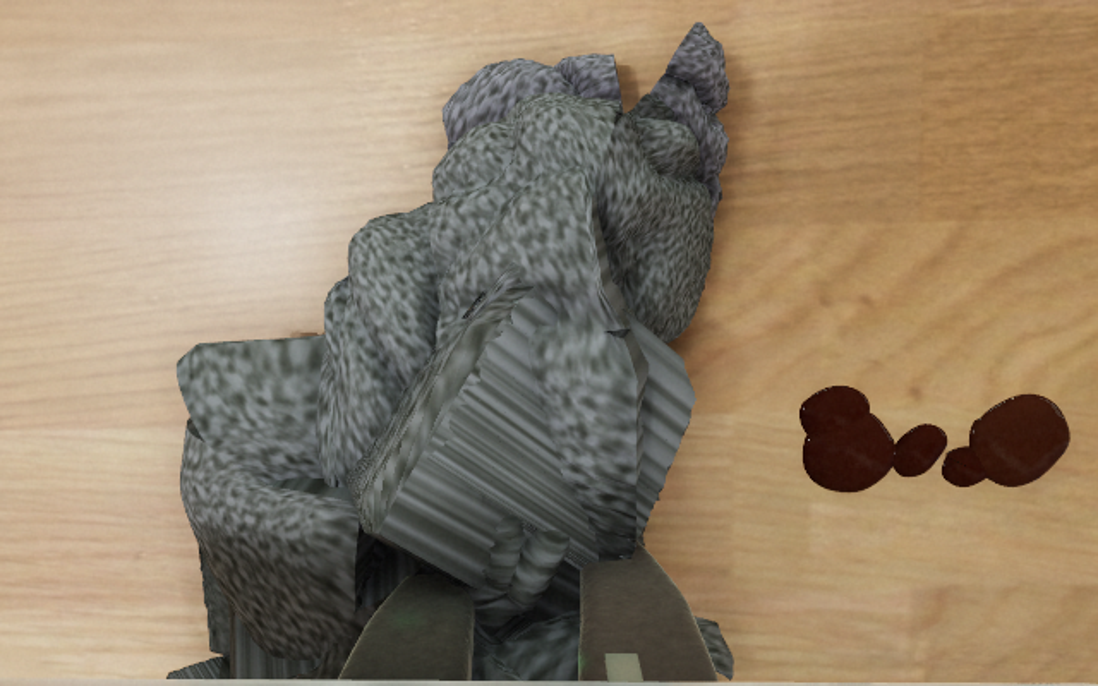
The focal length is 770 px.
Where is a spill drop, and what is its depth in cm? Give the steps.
Location: (1016, 458)
Endpoints: (981, 461), (1063, 416)
Apparent span = sqrt((1063 - 981)^2 + (461 - 416)^2) = 94 px
Physical span: about 2.4 cm
Depth = focal length * physical span / apparent span = 770 * 2.4 / 94 = 19.7 cm
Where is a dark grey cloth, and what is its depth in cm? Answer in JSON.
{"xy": [493, 448], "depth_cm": 14.5}
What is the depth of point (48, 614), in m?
0.21
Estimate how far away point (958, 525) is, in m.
0.21
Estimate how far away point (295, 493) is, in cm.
16.0
